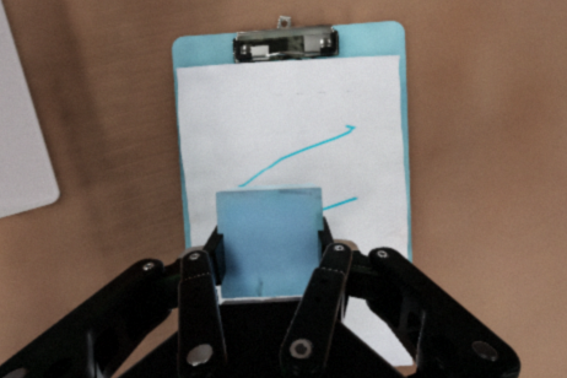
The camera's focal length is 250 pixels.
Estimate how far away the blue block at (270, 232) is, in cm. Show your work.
Physical size: about 6.3 cm
Opposite edges: (268, 185), (273, 296)
Size in pixels = sqrt((273 - 268)^2 + (296 - 185)^2) = 111 px
Distance from the camera = focal length * physical size / size in pixels = 250 * 6.3 / 111 = 14.2 cm
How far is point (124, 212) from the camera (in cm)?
25.3
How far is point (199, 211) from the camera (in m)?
0.243
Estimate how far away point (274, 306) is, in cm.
8.6
